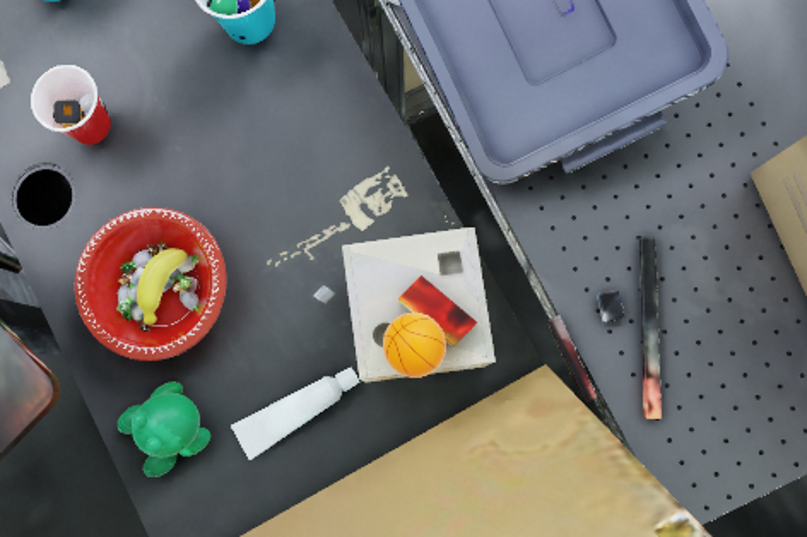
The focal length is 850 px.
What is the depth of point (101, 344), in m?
1.027
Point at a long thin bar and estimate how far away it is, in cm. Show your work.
Pixel: (648, 385)
Edge pixels: (647, 236), (652, 418)
Span in pixels = √((652 − 647)² + (418 − 236)²) = 182 px
Actual span ≈ 18.9 cm
Depth = focal length × actual span ÷ span in pixels = 850 × 18.9 ÷ 182 = 88.3 cm
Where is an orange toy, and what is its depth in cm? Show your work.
Pixel: (419, 358)
Edge pixels: (391, 322), (436, 367)
Span in pixels = √((436 − 391)² + (367 − 322)²) = 64 px
Actual span ≈ 6.1 cm
Depth = focal length × actual span ÷ span in pixels = 850 × 6.1 ÷ 64 = 81.0 cm
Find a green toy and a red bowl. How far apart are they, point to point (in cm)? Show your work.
Green toy: pixel (163, 413), depth ≈ 93.7 cm
Red bowl: pixel (105, 248), depth ≈ 100.3 cm
Offset across the image ≈ 20.0 cm
Depth offset = 100.3 − 93.7 = 6.6 cm
Distance = √(offset across the image² + depth offset²) = √(20.0² + 6.6²) = 21.1 cm
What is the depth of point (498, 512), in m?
0.790
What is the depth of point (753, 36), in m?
0.928
